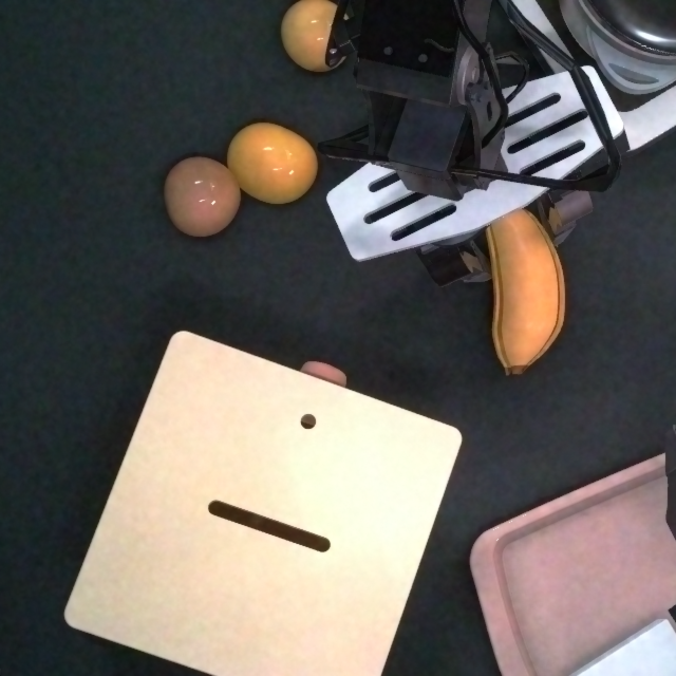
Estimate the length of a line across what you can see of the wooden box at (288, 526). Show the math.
True size ≈ 14.9 cm
Endpoints: (119, 468), (416, 571)
Size in the image = √((416 - 119)² + (571 - 468)²) = 314 px
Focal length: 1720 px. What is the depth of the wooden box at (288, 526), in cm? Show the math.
Distance from the camera = focal length × true size / size in the image = 1720 × 14.9 / 314 = 81.6 cm
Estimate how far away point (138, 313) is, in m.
0.935
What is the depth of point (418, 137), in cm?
77.5
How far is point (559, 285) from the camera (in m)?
0.951
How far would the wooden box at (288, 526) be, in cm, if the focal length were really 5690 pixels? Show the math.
Distance from the camera = focal length × true size / size in the image = 5690 × 14.9 / 314 = 270.0 cm
